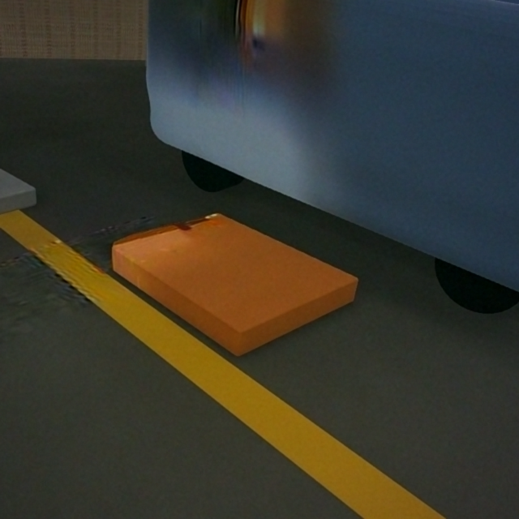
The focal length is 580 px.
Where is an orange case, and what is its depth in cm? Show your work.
Pixel: (225, 272)
Edges: (125, 237), (308, 322)
Span in the image = √((308 − 125)² + (322 − 237)²) = 202 px
True span ≈ 26.3 cm
Depth = focal length × true span ÷ span in the image = 580 × 26.3 ÷ 202 = 75.5 cm
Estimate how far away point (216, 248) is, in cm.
75.9
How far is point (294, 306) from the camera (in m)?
0.661
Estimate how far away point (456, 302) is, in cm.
77.5
